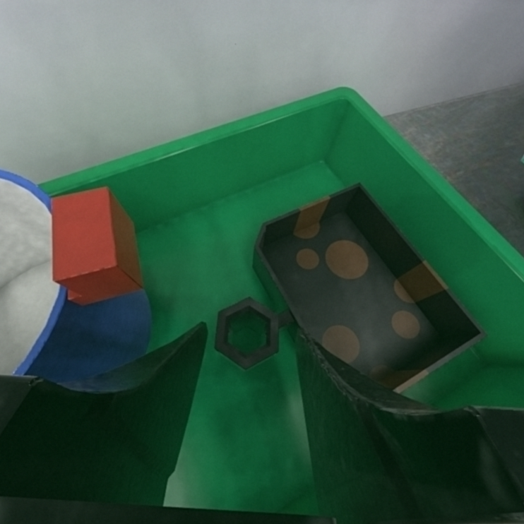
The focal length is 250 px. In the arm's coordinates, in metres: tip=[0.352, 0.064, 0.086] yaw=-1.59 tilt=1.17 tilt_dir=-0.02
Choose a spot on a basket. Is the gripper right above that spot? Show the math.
Basket: pixel (360, 268)
Where the gripper would land: (249, 335)
Gap right in the image ≈ 0.084 m
Gap up in the image ≈ 0.057 m
Image right, in the arm's axes = (cos(yaw), sin(yaw)) = (cos(-1.59), sin(-1.59)) = (-0.019, -1.000)
Image up, in the arm's axes = (-sin(yaw), cos(yaw)) = (1.000, -0.019)
Move = gap right × image right + gap up × image up = 0.084 × (-0.019, -1.000) + 0.057 × (1.000, -0.019) = (0.055, -0.085) m
New position = tip + move = (0.352, 0.064) + (0.055, -0.085) = (0.407, -0.021) m
Length of the move = √(0.055² + (-0.085)²) = 0.101 m
Lined up (within 0.02 m)? 0.101 ≥ 0.02, so no
